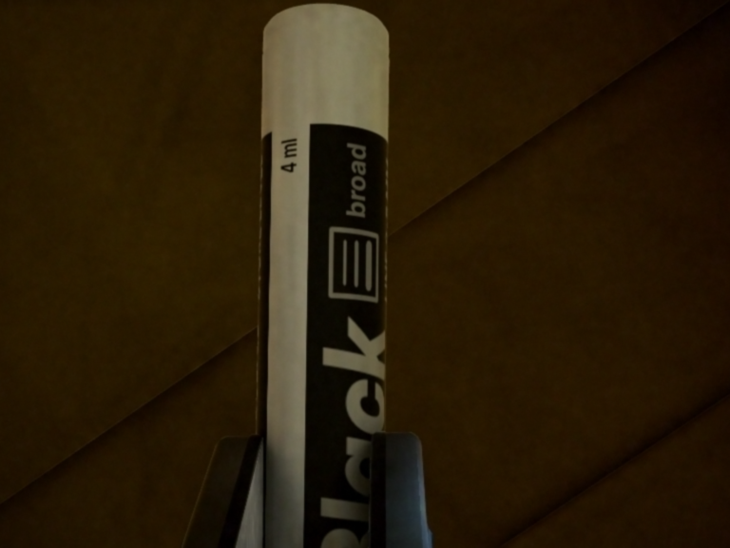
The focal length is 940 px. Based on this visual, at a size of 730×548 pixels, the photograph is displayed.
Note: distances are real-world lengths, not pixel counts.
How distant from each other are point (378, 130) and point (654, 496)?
0.536ft

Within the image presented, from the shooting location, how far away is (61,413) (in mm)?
249

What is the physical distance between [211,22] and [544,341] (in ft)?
0.395

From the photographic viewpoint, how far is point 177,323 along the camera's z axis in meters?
0.247

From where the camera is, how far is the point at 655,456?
0.822ft

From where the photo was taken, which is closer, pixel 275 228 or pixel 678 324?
pixel 275 228

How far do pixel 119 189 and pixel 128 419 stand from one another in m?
0.062

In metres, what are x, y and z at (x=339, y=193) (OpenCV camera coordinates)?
(-0.003, -0.011, 0.125)

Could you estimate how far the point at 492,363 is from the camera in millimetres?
252

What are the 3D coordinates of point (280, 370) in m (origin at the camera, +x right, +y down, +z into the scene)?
(-0.011, 0.013, 0.122)

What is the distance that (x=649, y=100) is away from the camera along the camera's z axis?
0.806ft

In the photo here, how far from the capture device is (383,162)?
132mm

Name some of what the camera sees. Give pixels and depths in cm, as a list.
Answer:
- marker (346, 374): 12.2 cm

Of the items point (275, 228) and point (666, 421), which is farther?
point (666, 421)

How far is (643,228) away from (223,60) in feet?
0.389

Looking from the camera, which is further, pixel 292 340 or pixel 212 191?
pixel 212 191

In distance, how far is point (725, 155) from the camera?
24.7cm

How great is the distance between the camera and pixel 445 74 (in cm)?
24.1
